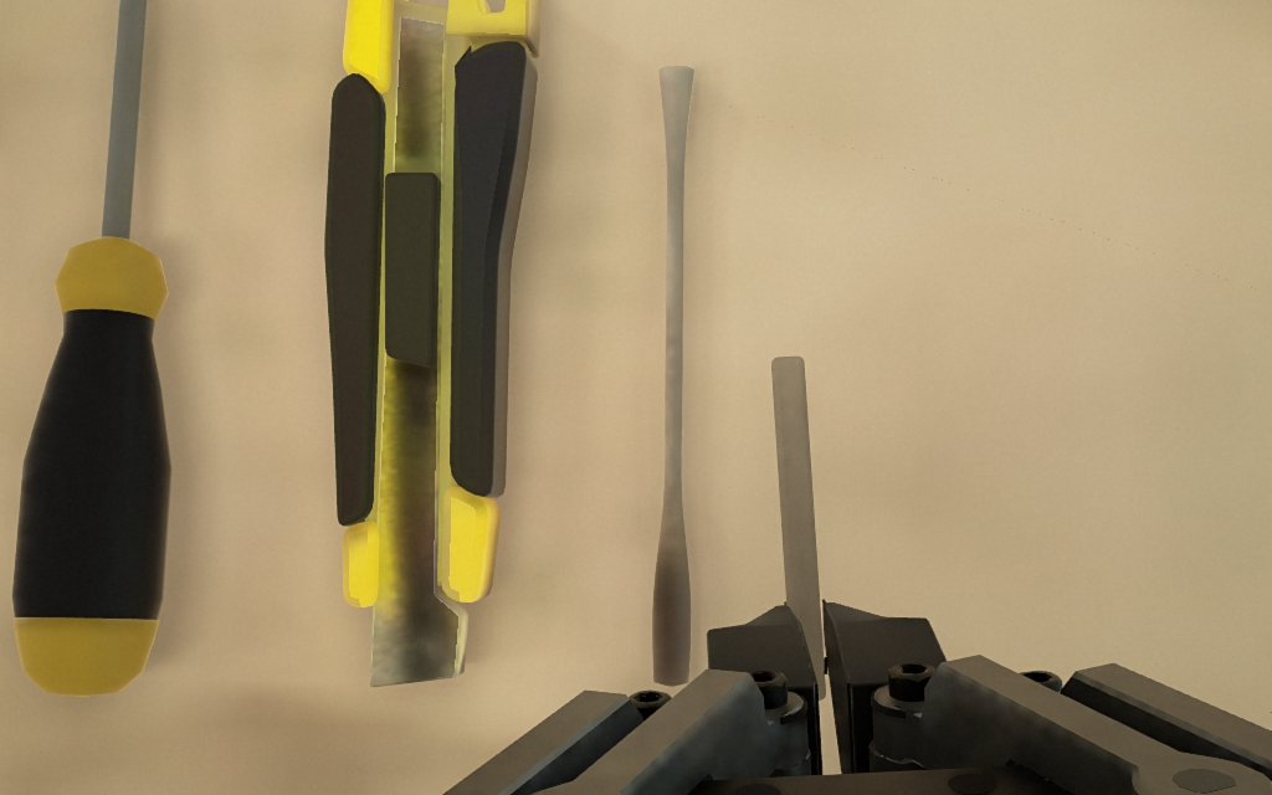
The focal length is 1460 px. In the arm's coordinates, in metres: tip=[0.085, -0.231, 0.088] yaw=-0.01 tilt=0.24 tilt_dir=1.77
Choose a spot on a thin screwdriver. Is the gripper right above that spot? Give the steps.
Thin screwdriver: pixel (665, 641)
Where the gripper would land: (800, 592)
Error right in the image ≈ -0.027 m
Error up in the image ≈ -0.008 m
Image right, in the arm's axes = (cos(yaw), sin(yaw)) = (cos(-0.01), sin(-0.01)) = (1.000, -0.010)
Image up, in the arm's axes = (-sin(yaw), cos(yaw)) = (0.010, 1.000)
Move = error right × image right + error up × image up = -0.027 × (1.000, -0.010) + (-0.008) × (0.010, 1.000) = (-0.027, -0.008) m
Target = tip + move = (0.085, -0.231) + (-0.027, -0.008) = (0.058, -0.239) m
Distance to move = √((-0.027)² + (-0.008)²) = 0.028 m
Lined up (within 0.02 m)? 0.028 ≥ 0.02, so no
